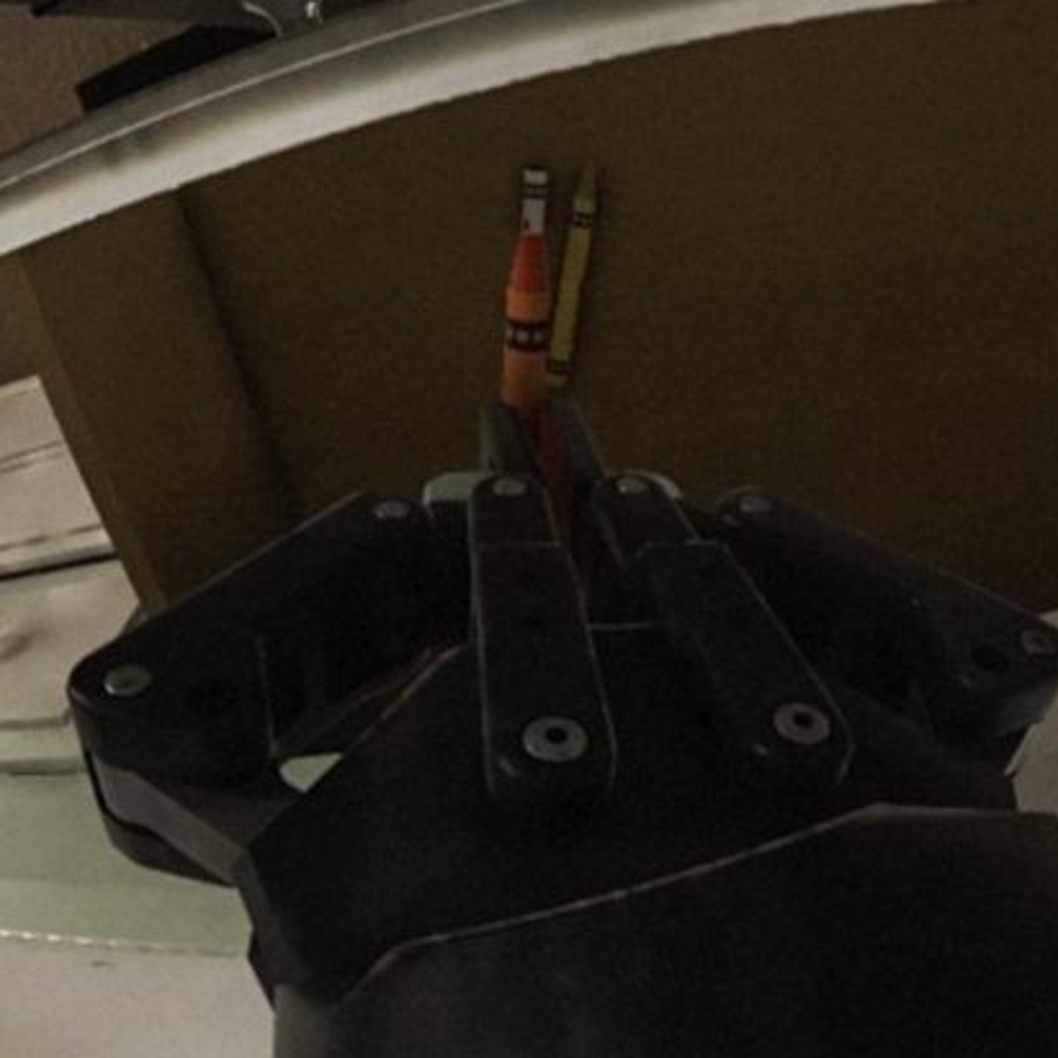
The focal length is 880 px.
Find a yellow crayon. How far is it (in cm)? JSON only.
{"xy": [570, 297], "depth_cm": 33.0}
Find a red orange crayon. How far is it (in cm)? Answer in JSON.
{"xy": [531, 253], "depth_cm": 15.4}
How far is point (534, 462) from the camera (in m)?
0.14
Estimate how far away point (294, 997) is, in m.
0.06
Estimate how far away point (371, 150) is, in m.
0.33
